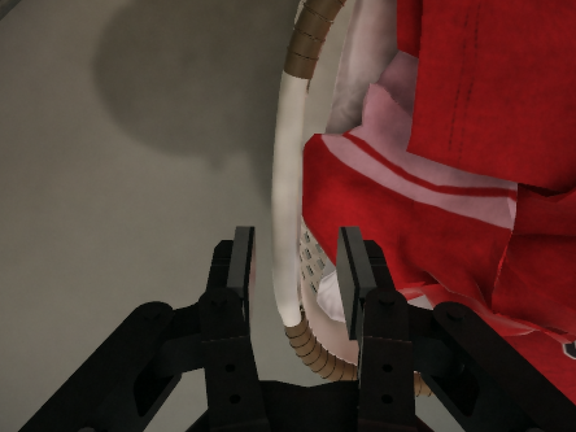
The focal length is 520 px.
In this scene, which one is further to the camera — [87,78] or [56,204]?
[56,204]

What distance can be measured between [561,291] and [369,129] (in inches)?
4.23

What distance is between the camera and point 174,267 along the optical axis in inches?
15.79

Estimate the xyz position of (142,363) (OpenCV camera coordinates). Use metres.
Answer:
(-0.037, 0.038, 0.129)

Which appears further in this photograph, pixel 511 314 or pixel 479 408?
pixel 511 314

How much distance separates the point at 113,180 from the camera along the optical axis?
357 millimetres

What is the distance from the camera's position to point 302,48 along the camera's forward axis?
17.2 cm

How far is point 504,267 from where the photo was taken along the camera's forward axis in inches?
9.00

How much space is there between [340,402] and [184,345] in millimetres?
48

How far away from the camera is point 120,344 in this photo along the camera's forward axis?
13.1 cm

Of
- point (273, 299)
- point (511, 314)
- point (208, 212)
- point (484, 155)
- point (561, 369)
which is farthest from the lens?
point (273, 299)

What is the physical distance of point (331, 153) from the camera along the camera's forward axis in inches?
9.60

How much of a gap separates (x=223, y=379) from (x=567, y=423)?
0.077 meters

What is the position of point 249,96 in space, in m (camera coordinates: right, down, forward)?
(-0.025, -0.078, 0.337)

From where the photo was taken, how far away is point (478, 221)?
0.236m

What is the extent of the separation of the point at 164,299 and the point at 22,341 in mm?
126

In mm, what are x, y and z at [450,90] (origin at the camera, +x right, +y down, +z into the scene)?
(64, -50, 206)

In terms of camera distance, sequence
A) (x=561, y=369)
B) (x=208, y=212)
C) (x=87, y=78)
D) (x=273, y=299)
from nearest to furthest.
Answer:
1. (x=561, y=369)
2. (x=87, y=78)
3. (x=208, y=212)
4. (x=273, y=299)

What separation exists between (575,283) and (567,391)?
7.9 cm

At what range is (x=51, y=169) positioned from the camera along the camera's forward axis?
0.347 m

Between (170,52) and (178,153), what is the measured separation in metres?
0.067

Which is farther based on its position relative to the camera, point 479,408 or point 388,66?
point 388,66

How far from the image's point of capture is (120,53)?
31.3cm
